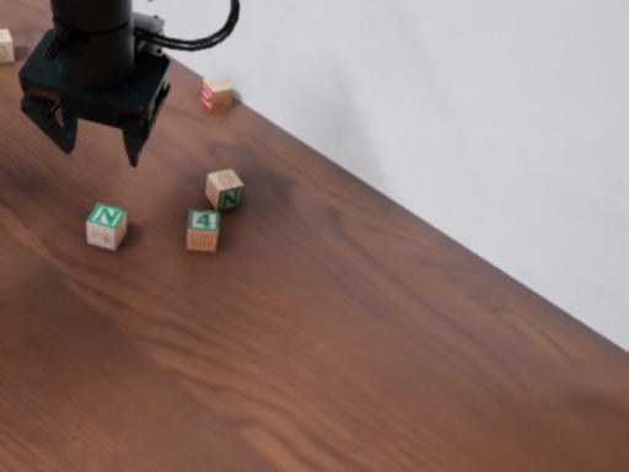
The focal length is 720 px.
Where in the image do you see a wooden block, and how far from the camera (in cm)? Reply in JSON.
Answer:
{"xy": [213, 89], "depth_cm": 88.9}

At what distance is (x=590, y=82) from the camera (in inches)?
25.06

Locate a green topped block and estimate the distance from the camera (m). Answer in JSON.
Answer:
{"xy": [204, 226], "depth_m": 0.712}

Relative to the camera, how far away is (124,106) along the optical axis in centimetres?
54.7

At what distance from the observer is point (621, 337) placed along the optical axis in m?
0.74

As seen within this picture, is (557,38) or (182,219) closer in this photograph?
(557,38)

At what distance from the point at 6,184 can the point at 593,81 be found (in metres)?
0.58

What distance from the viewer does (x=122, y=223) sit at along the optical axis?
0.70 meters

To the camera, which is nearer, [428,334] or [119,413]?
[119,413]

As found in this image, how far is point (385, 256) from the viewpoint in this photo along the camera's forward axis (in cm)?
77.5

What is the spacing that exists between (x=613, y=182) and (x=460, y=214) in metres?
0.18

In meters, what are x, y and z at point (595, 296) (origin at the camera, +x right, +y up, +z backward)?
(0.288, -0.062, -0.735)

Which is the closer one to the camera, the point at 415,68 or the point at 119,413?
the point at 119,413

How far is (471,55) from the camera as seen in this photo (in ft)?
2.29

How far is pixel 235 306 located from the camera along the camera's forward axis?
685 millimetres

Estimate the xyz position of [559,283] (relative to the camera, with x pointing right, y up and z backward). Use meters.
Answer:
(0.258, -0.050, -0.755)

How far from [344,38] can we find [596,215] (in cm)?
32.2

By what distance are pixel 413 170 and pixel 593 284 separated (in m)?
0.23

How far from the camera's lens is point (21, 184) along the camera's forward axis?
2.452 ft
